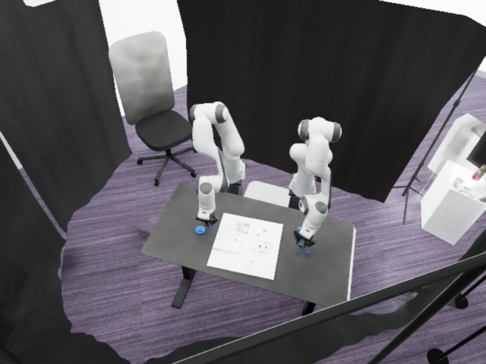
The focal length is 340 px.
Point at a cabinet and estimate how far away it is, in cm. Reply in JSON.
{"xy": [440, 202], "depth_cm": 281.4}
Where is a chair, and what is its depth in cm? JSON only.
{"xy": [149, 111], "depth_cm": 326.9}
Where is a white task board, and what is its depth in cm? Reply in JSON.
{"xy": [248, 242], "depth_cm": 205.6}
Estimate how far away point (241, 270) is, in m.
1.930
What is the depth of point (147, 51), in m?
2.876
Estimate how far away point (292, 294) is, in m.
1.849
